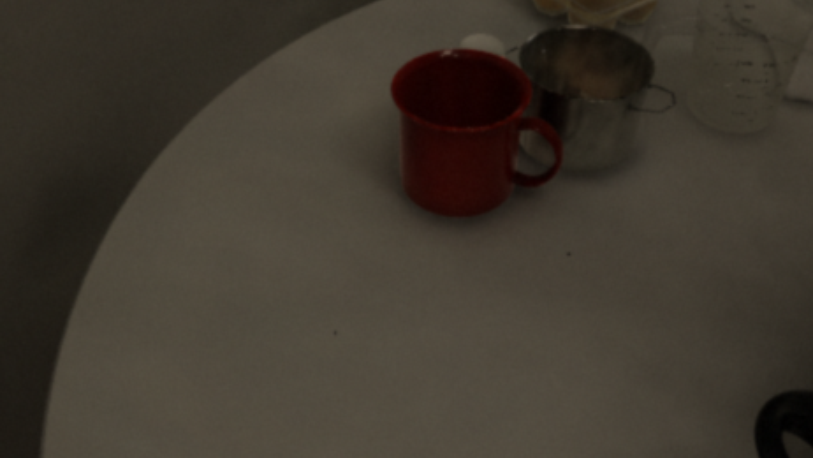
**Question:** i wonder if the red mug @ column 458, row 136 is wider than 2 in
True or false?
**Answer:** true

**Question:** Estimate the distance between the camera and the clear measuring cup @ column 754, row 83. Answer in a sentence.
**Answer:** The clear measuring cup @ column 754, row 83 appears at a camera distance of 26.6 in.

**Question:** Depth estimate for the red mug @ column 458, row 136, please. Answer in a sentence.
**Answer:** The distance between the lens and the red mug @ column 458, row 136 is 23.1 in.

